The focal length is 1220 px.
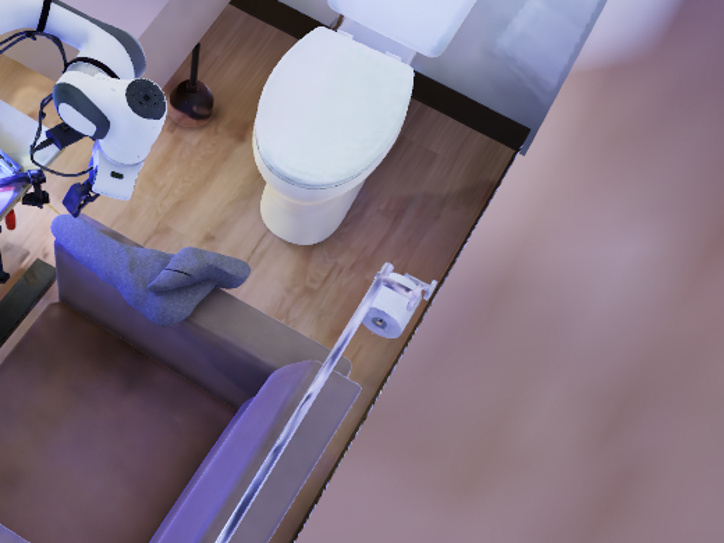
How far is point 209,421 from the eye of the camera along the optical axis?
8.892 ft

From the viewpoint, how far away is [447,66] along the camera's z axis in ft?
11.897

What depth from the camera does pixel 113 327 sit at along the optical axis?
275.7 centimetres

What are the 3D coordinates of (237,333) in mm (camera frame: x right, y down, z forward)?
(-260, 129, 2532)

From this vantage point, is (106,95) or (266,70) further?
(266,70)

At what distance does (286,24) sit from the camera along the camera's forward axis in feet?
12.502

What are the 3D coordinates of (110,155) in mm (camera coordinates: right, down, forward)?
(-402, -187, 1927)

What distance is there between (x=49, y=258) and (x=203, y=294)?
0.961 m

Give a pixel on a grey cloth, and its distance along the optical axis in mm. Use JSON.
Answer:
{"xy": [141, 283], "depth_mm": 2507}

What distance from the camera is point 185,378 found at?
2771 mm

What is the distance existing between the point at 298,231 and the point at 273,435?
4.058 feet

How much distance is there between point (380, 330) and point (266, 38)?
132.0 cm

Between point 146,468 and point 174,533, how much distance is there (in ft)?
1.352

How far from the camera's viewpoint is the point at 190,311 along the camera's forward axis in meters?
2.509

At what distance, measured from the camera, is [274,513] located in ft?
7.187

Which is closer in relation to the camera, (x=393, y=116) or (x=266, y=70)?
(x=393, y=116)

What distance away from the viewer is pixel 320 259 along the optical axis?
11.388ft
